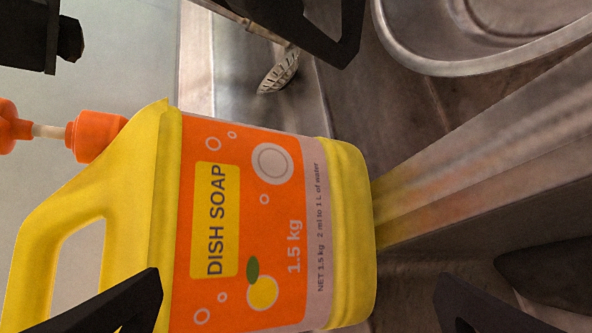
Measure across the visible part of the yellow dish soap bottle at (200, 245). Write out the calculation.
Real span ≈ 21.4 cm
Endpoints: (35, 209), (376, 285)
Span in the image = √((376 − 35)² + (285 − 209)²) = 349 px
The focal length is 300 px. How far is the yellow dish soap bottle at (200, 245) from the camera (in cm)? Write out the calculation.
Depth = focal length × real span / span in the image = 300 × 21.4 / 349 = 18.4 cm
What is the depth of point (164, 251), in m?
0.157
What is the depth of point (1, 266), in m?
0.254
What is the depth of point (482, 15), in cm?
39.3
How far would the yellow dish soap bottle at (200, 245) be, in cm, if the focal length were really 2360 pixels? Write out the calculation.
Depth = focal length × real span / span in the image = 2360 × 21.4 / 349 = 144.7 cm
